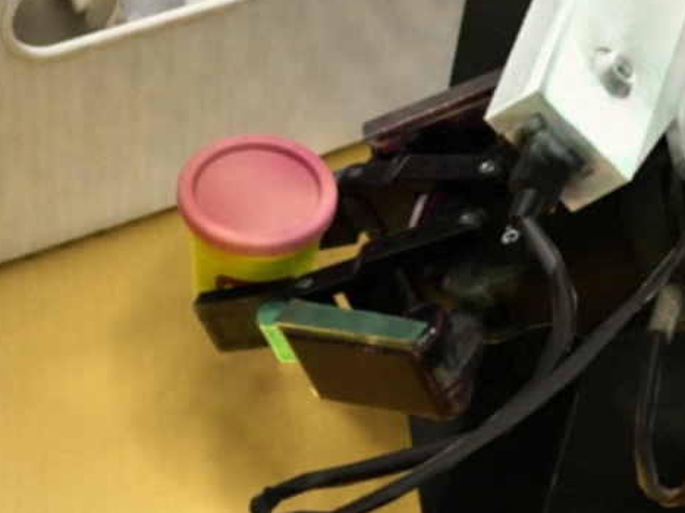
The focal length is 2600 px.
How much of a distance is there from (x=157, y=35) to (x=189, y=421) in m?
0.131

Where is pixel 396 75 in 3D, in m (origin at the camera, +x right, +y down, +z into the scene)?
(0.020, -0.067, 0.960)

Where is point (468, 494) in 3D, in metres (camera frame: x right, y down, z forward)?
(0.083, 0.157, 1.711)

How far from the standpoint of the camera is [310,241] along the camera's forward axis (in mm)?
825

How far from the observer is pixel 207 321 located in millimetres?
844

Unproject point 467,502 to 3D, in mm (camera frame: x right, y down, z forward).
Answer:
(82, 162, 1706)

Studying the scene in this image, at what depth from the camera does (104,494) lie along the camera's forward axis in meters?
0.856

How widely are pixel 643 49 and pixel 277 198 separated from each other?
0.161m

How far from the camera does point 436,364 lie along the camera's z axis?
0.768m

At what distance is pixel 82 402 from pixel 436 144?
0.148 metres

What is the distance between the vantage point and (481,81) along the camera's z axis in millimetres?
859

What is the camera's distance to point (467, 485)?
1716mm

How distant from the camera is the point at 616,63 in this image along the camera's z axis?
0.699 metres

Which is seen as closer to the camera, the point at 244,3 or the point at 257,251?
the point at 257,251

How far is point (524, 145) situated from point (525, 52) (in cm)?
2.8

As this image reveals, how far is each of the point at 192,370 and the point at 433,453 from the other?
0.271 metres

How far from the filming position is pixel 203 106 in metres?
0.915

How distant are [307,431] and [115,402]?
2.60 inches

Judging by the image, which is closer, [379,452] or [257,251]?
[257,251]

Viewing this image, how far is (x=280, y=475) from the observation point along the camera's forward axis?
866mm
